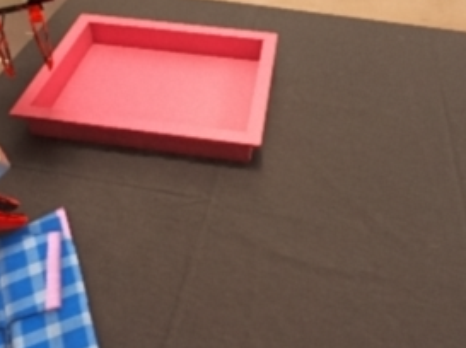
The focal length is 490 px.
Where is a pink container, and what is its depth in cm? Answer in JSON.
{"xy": [178, 75], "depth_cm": 89.3}
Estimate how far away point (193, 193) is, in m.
0.698
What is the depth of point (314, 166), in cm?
74.1
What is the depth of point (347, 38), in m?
1.003
